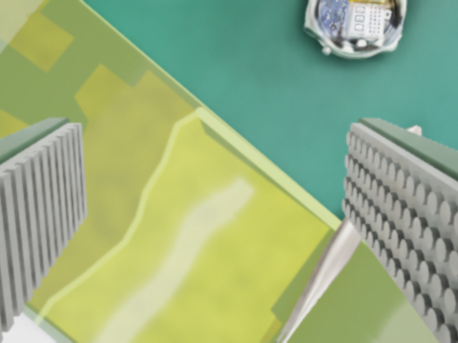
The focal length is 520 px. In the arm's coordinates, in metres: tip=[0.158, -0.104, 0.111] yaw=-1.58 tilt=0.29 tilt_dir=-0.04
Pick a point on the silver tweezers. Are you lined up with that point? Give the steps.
Silver tweezers: pixel (315, 289)
Spot straight below the gripper: (210, 177)
Error right in the image ~ 0.047 m
Error up in the image ~ -0.052 m
Image right, in the arm's axes = (cos(yaw), sin(yaw)) = (cos(-1.58), sin(-1.58)) = (-0.009, -1.000)
Image up, in the arm's axes = (-sin(yaw), cos(yaw)) = (1.000, -0.009)
Move = error right * image right + error up * image up = 0.047 * (-0.009, -1.000) + (-0.052) * (1.000, -0.009) = (-0.052, -0.047) m
Goal = tip + move = (0.158, -0.104) + (-0.052, -0.047) = (0.106, -0.151) m
Distance to move = sqrt((-0.052)**2 + (-0.047)**2) = 0.070 m
Lined up (within 0.02 m)? 0.070 >= 0.02, so no
